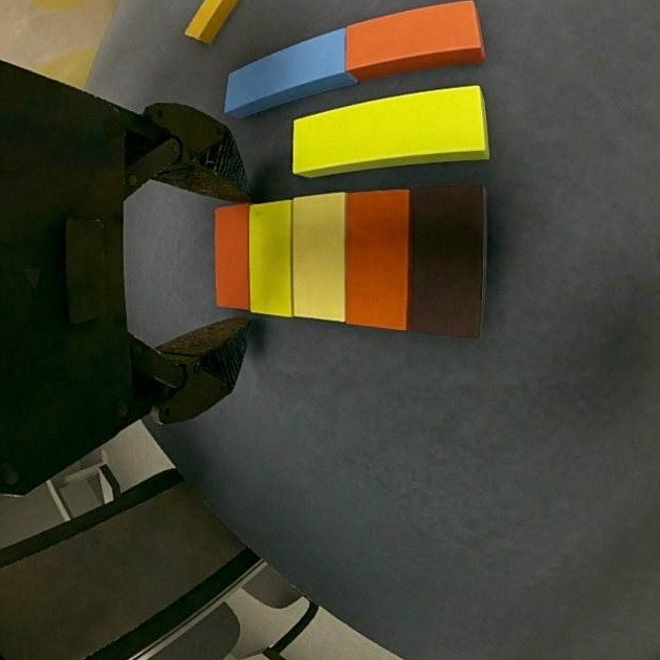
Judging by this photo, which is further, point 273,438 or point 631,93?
point 273,438

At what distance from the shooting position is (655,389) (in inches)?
3.72

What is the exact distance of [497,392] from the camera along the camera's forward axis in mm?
134

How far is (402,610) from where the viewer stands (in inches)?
7.49

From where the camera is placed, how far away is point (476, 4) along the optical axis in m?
0.097

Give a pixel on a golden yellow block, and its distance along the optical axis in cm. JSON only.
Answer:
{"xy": [215, 3], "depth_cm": 16.3}

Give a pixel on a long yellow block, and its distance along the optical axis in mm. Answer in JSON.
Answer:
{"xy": [458, 116], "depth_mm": 107}

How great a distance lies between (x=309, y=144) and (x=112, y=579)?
378 millimetres

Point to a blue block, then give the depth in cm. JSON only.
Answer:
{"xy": [271, 73], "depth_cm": 14.7}

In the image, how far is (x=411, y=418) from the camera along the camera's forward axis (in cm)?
15.9

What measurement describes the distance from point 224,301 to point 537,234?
6.44 inches

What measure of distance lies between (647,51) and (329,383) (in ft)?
0.752

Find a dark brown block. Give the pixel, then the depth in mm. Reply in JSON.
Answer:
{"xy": [442, 259], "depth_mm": 123}

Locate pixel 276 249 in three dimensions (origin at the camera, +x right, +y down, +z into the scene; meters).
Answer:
(-0.027, -0.039, 0.165)

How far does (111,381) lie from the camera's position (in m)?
0.070

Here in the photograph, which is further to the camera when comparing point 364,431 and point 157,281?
point 157,281

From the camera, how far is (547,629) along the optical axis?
0.434 feet

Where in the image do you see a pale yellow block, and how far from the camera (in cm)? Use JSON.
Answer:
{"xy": [317, 263], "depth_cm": 15.4}

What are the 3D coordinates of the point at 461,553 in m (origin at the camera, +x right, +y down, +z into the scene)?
(0.072, 0.129, 0.157)

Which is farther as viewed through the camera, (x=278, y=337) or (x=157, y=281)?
(x=157, y=281)

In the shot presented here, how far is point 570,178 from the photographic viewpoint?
0.330 ft

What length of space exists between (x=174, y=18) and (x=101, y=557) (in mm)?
519

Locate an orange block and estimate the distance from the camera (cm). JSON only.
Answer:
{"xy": [372, 257], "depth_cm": 13.9}
